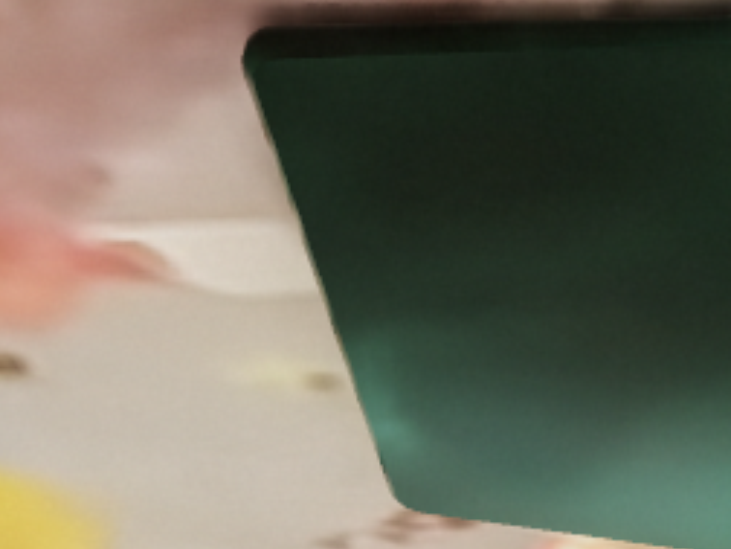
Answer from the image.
For this image, is the camera closer to the green slab located at (x=590, y=350) or not, when compared with the spot at pixel (x=343, y=33)? True or false?
=> false
What is the depth value of the spot at pixel (x=395, y=469)? Round it.
=> 14 cm
i need the depth for the spot at pixel (x=213, y=318)
Round it.
=> 13 cm
